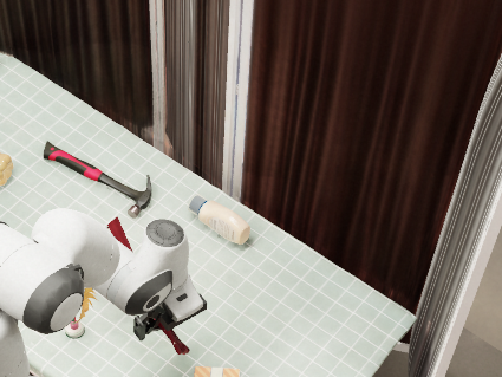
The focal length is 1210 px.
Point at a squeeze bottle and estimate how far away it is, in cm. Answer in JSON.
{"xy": [220, 223], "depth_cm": 265.5}
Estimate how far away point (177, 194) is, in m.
2.746
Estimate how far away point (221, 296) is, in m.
2.615
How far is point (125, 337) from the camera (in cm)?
253.8
